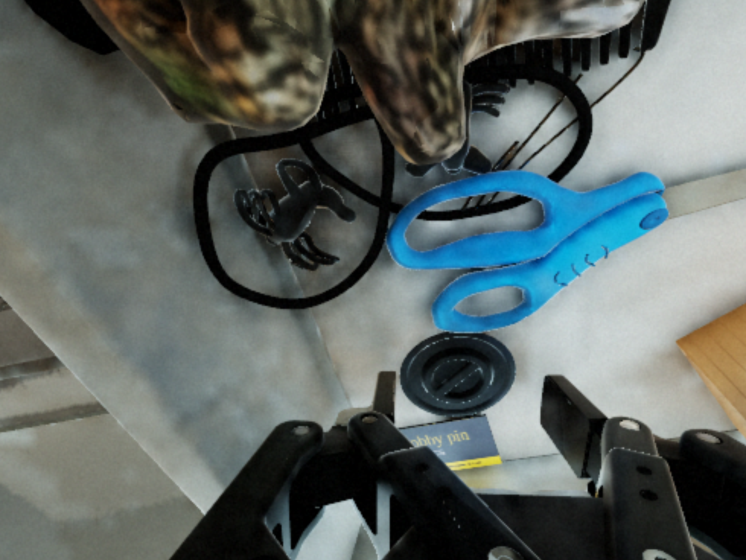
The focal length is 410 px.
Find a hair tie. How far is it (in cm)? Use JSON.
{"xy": [297, 136], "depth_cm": 11.3}
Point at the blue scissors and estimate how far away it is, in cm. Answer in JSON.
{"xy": [568, 227], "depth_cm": 13.3}
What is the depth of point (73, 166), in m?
0.085
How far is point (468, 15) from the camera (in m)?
0.075
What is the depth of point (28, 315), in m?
0.085
